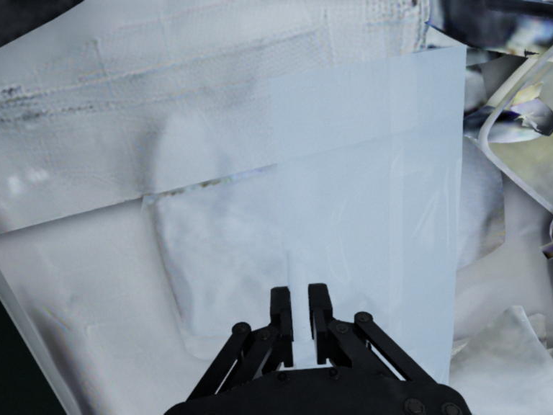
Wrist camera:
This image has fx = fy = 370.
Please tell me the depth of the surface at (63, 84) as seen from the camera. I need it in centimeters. 20.3 centimeters
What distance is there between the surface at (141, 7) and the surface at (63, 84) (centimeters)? 6.0 centimeters
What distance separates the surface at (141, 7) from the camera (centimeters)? 19.2 centimeters
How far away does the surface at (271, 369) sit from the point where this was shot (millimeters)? 143 millimeters
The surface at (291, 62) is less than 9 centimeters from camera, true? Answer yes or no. No
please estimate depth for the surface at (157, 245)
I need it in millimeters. 241 millimeters
